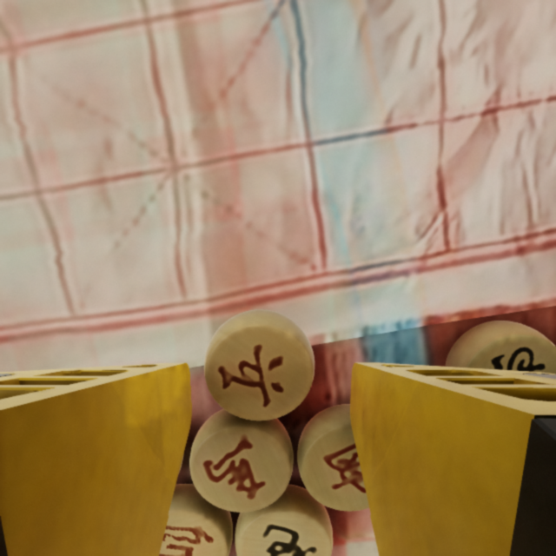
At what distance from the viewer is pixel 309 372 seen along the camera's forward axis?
97 millimetres

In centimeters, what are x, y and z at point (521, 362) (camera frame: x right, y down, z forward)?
(5.6, 2.0, 9.7)

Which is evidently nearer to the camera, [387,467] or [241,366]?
[387,467]

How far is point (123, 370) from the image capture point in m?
0.071

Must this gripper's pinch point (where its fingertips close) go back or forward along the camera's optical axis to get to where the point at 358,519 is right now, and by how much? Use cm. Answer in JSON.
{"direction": "forward", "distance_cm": 2.7}

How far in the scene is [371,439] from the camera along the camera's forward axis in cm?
7.7

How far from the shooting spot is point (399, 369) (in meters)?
0.071

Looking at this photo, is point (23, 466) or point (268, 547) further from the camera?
point (268, 547)

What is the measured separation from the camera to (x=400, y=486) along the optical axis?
0.061 metres

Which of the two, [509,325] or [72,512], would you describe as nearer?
[72,512]

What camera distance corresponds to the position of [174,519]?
10.7 cm

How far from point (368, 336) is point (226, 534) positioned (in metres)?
0.064

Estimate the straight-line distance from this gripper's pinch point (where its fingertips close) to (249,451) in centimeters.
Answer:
2.0

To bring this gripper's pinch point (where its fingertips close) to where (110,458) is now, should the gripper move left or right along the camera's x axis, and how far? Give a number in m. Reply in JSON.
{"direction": "left", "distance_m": 0.020}

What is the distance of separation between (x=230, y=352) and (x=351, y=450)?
39mm

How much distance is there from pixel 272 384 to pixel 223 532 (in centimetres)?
4.5

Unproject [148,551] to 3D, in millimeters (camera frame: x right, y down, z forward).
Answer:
(-21, 44, 67)

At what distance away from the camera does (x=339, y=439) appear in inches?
3.99

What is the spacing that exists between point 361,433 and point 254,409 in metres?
0.027

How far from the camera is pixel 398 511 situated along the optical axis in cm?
6.2

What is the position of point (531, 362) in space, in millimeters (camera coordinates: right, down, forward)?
(59, 20, 97)

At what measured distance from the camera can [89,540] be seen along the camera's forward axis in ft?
0.156

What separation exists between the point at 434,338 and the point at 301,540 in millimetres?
63

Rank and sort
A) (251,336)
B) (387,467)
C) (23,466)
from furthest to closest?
(251,336) > (387,467) > (23,466)

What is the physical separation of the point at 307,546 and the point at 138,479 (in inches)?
2.68

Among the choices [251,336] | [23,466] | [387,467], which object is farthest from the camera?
[251,336]

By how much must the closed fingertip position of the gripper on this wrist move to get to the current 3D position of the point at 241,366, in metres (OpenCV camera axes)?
(-0.007, -0.005, 0.003)
